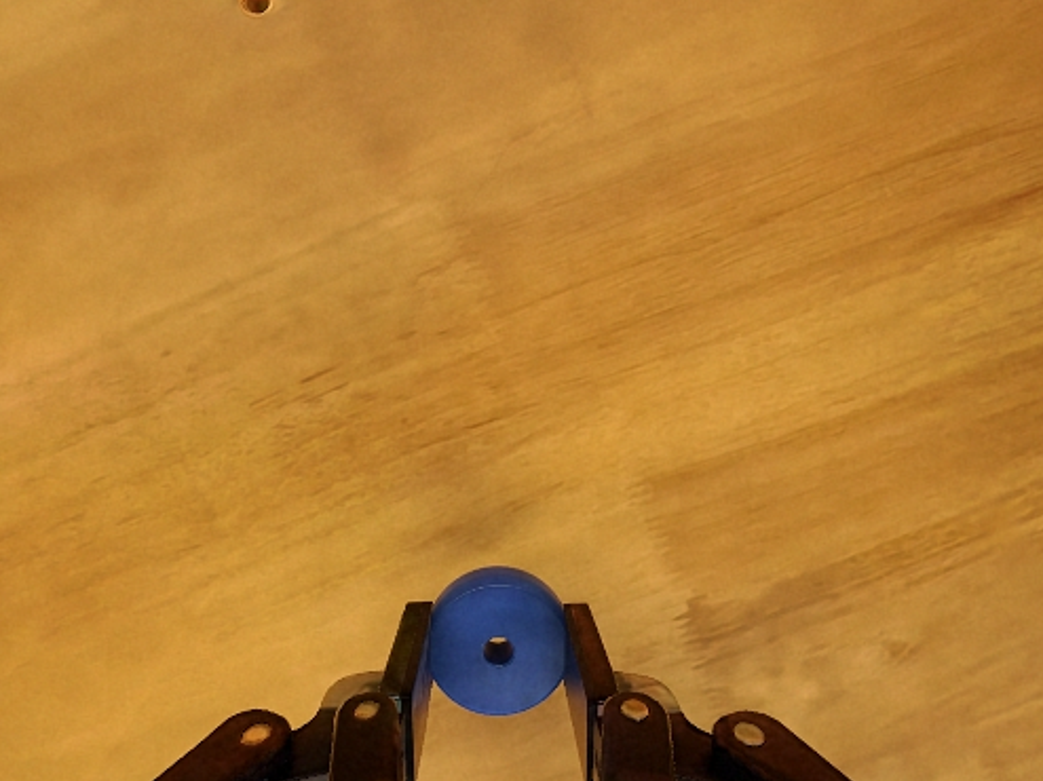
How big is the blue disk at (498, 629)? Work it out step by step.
Physical size ≈ 3.9 cm
Opposite edges: (498, 565), (498, 715)
Size in the image = 715 − 565 = 150 px
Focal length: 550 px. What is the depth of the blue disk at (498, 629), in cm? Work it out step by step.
Depth = focal length × physical size / size in the image = 550 × 3.9 / 150 = 14.3 cm
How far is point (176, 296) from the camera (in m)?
0.172
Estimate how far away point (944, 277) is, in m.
0.172
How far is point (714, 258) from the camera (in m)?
0.171
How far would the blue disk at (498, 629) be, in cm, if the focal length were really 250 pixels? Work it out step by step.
Depth = focal length × physical size / size in the image = 250 × 3.9 / 150 = 6.5 cm
